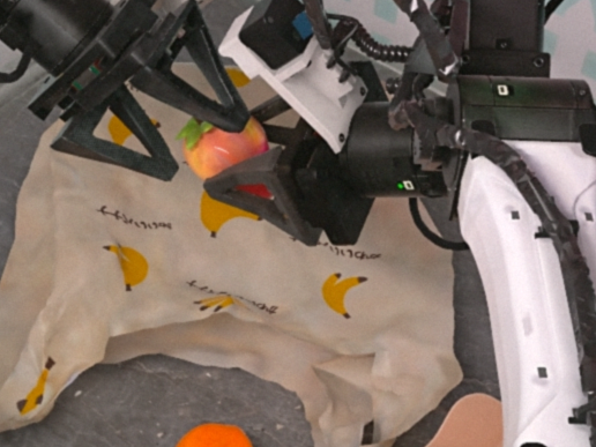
depth check: the spot at pixel (124, 155) vs the spot at pixel (575, 340), which is farther

The spot at pixel (124, 155).

What is the distance between the camera and the spot at pixel (87, 123)?

77.1 centimetres.

Using depth, how far is the spot at pixel (273, 330) from the spot at pixel (195, 261)?

8.9 centimetres.

What depth does the camera see the spot at pixel (195, 261) at?

101.3 centimetres.

